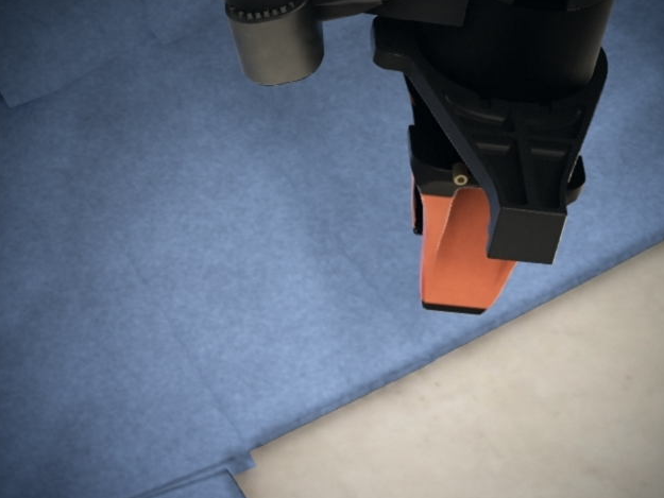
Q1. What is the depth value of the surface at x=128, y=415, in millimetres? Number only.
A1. 874

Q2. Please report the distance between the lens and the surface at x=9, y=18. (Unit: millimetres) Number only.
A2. 1005

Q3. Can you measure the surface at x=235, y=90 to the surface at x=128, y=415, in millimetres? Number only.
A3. 172

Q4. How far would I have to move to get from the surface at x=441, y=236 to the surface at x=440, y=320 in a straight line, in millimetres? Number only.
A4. 146

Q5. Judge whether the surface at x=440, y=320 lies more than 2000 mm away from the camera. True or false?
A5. False

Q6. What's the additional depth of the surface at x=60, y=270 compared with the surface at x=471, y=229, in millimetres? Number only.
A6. 166

